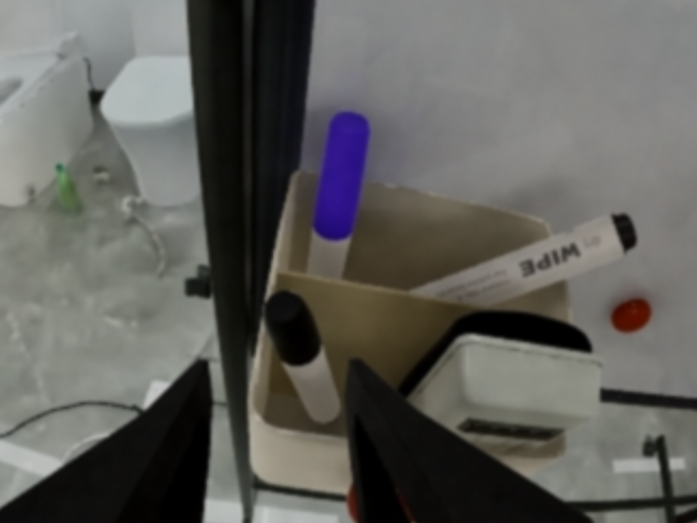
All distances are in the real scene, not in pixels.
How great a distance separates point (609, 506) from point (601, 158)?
0.81 metres

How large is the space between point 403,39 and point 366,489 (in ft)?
0.45

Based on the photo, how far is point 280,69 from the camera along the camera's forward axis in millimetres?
150

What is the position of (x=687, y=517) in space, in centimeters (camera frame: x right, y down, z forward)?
(103.0, 68.3, 90.9)

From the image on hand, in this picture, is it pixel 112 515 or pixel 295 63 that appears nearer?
pixel 112 515

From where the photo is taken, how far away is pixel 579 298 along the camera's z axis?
0.781 feet

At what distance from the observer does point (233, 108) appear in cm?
15.3

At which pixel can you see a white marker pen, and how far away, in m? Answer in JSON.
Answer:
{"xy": [573, 250], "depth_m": 0.158}

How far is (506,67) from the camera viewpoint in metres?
0.15

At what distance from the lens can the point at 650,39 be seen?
128mm

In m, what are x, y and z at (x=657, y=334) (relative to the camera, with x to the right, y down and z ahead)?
(0.215, 0.043, 0.259)

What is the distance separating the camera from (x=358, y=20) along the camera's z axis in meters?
0.14

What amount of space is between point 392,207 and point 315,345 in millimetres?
76

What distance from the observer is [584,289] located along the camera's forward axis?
23.2cm

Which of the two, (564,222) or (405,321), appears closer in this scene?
(405,321)

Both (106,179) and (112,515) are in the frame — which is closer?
(112,515)

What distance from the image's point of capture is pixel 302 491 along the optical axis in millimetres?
629

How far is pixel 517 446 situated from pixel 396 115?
0.433 ft
